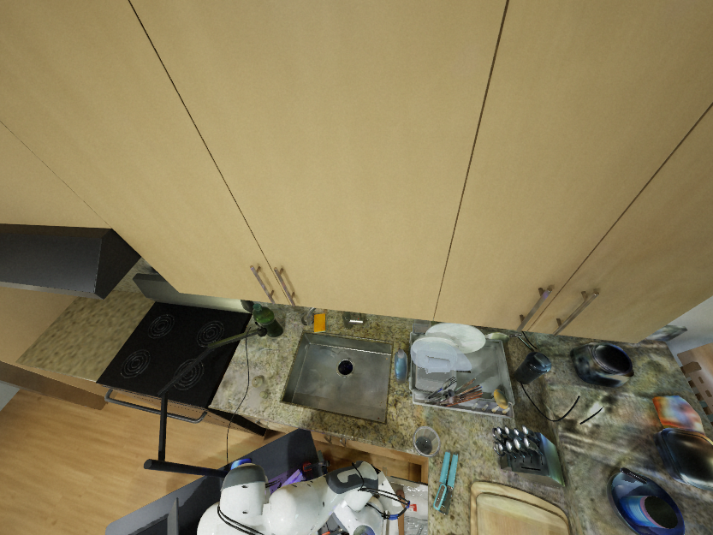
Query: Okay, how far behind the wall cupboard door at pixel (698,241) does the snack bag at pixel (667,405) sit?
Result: 0.546 m farther.
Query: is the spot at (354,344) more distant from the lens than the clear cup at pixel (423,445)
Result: yes
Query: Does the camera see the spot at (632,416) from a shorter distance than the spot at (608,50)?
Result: no
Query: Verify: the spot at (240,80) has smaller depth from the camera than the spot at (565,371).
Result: yes
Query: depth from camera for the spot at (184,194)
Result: I'd estimate 0.659 m.
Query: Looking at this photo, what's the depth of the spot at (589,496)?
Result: That's 0.971 m.
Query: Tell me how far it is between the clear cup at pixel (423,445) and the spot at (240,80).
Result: 1.390 m
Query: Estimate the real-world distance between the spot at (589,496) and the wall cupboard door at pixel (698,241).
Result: 0.940 m
